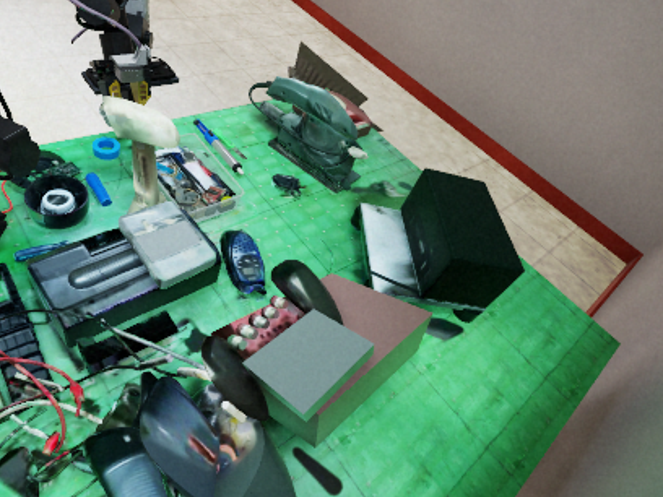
Question: Depth to the blue handheld radio located at (247, 273), please. Roughly is fine. Answer in a sentence.
Answer: The blue handheld radio located at (247, 273) sits about 0.76 meters away.

Question: Who's farther from the camera here, pixel (418, 190) or pixel (153, 286)? Answer in a sentence.
Answer: It would be pixel (418, 190).

Question: Need depth of pixel (257, 398) from the camera. Roughly is fine. Tell me briefly.
Answer: Somewhere near 0.49 meters.

Question: Give the depth of pixel (571, 431) relative to the camera. Roughly is fine. Answer in a sentence.
Answer: I'd say 1.02 meters.

